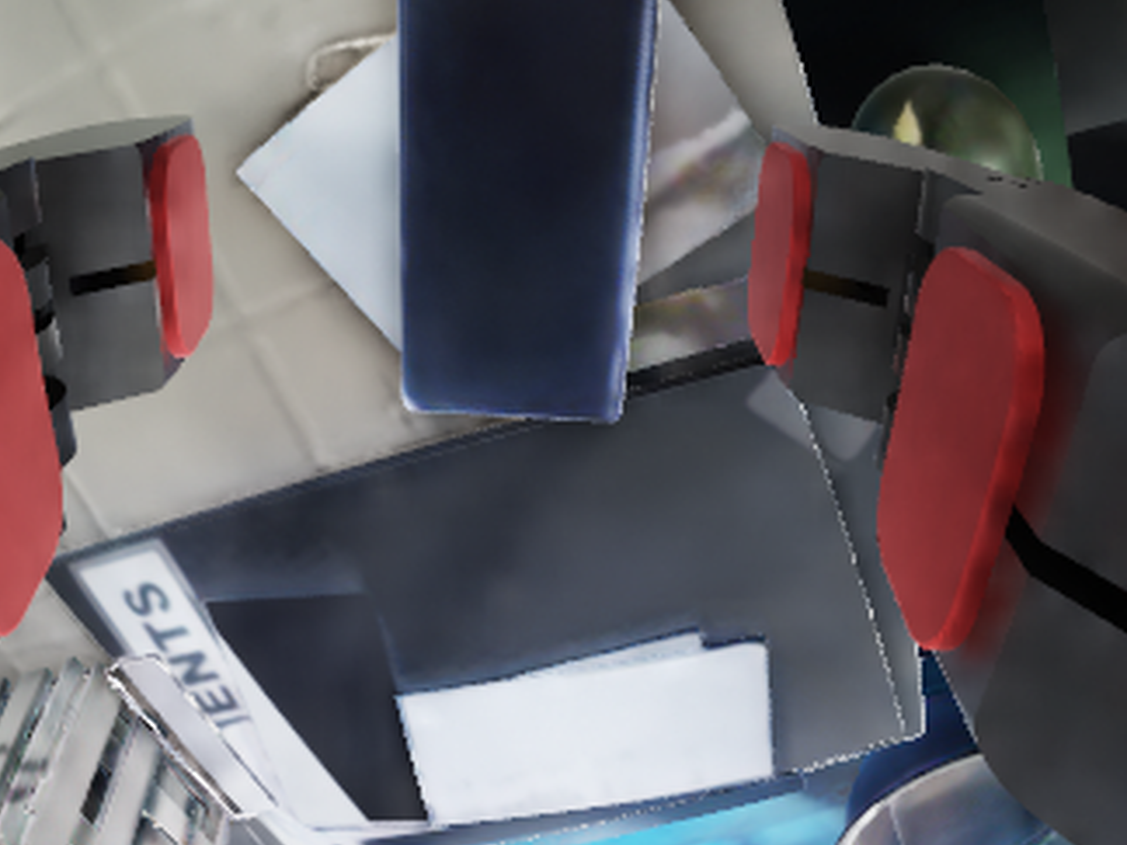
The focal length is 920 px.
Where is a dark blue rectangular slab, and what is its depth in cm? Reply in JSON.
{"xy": [478, 300], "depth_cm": 26.7}
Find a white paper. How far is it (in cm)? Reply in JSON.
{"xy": [561, 742], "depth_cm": 39.4}
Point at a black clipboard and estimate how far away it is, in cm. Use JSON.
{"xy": [394, 575], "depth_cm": 34.6}
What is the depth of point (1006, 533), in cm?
6.6
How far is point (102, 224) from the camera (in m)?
0.118
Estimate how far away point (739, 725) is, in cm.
38.7
